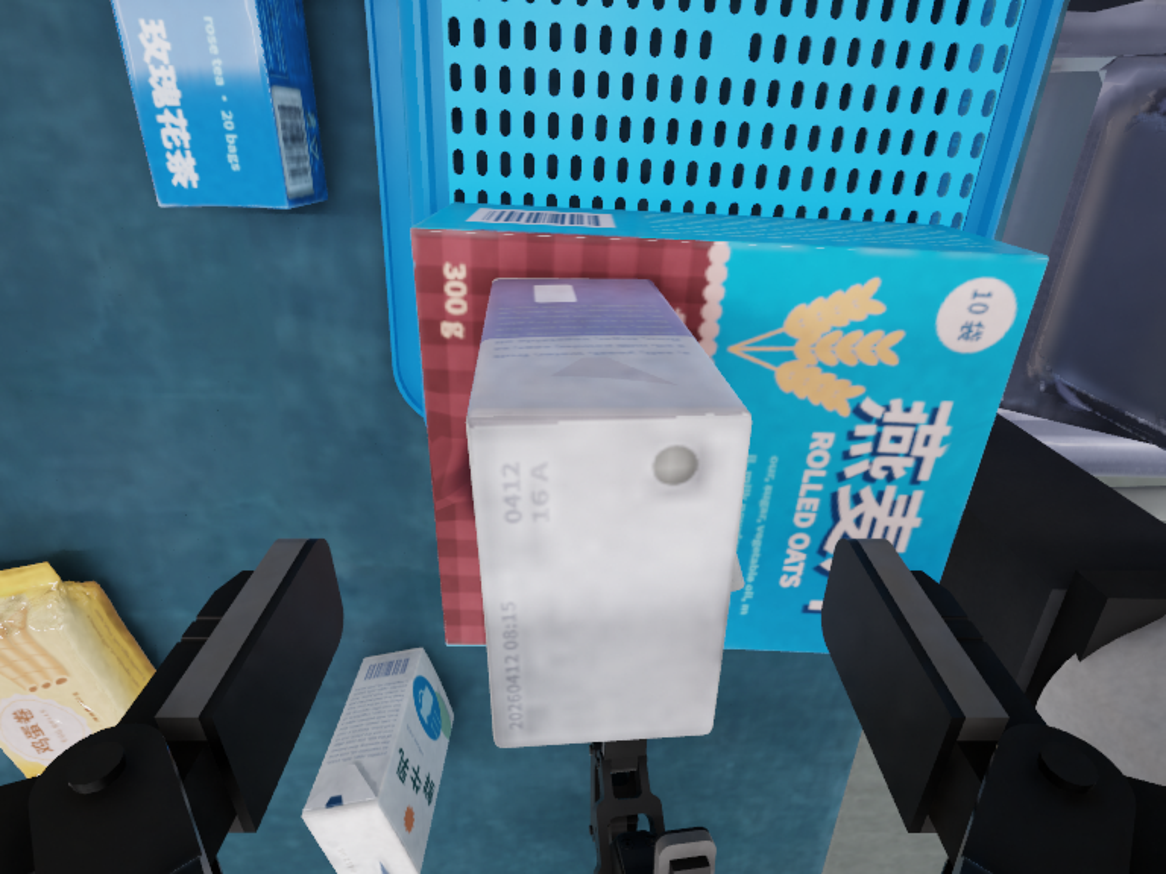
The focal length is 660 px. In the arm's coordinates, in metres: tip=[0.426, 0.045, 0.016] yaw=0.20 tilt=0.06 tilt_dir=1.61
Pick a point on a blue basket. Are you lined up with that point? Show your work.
Blue basket: pixel (422, 52)
Spot straight below the gripper: (580, 405)
Error right in the image: about -0.046 m
Error up in the image: about 0.092 m
Image right, in the arm's axes = (cos(yaw), sin(yaw)) = (cos(0.20), sin(0.20)) = (0.980, 0.199)
Image up, in the arm's axes = (-sin(yaw), cos(yaw)) = (-0.199, 0.980)
Move = error right * image right + error up * image up = -0.046 * (0.980, 0.199) + 0.092 * (-0.199, 0.980) = (-0.063, 0.081) m
New position = tip + move = (0.426, 0.045) + (-0.063, 0.081) = (0.363, 0.126) m
Length of the move = sqrt((-0.063)^2 + 0.081^2) = 0.103 m
Lined up (within 0.02 m)? 0.103 >= 0.02, so no
